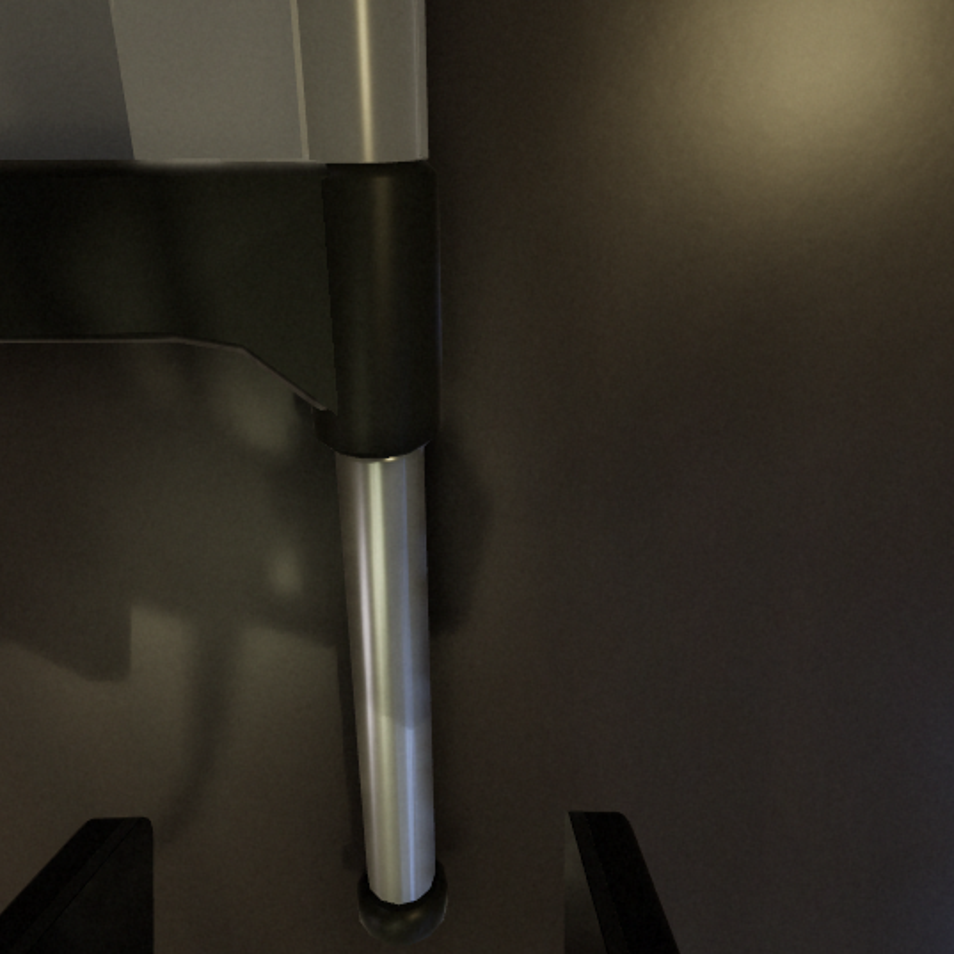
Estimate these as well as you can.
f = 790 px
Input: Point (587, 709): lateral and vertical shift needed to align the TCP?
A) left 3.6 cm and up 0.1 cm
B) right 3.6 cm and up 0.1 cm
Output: B)
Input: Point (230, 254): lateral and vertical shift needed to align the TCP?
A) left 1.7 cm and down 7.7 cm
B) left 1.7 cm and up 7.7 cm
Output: B)
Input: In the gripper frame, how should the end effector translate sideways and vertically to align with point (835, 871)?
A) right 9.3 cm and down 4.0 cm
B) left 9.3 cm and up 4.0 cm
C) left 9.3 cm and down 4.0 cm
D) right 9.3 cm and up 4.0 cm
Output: A)
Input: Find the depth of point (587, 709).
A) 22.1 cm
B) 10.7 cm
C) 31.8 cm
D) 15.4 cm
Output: D)
